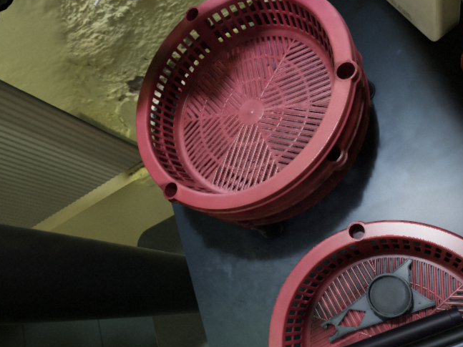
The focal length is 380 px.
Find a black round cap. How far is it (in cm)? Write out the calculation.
Pixel: (390, 303)
Endpoints: (366, 295), (412, 295)
Size in pixels = 412 - 366 = 46 px
True size ≈ 5.5 cm
Depth = focal length * true size / size in pixels = 380 * 5.5 / 46 = 45.4 cm
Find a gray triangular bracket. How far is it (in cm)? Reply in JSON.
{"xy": [368, 318], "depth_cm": 51.4}
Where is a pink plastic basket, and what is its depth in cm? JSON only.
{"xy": [251, 68], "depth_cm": 55.6}
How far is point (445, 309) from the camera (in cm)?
47.2
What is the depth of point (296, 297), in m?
0.578
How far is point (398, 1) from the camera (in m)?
0.565
